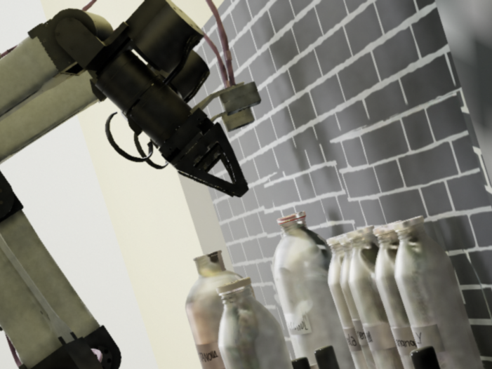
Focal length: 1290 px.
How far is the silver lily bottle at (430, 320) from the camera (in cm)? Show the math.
True span ≈ 6.2 cm
Edge pixels: (410, 327), (465, 310)
Apparent span = sqrt((465 - 410)^2 + (327 - 310)^2) = 58 px
Depth = focal length * true span / apparent span = 1290 * 6.2 / 58 = 137.9 cm
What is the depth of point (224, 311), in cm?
123.0
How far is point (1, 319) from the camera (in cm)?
148.1
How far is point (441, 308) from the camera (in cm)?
135.8
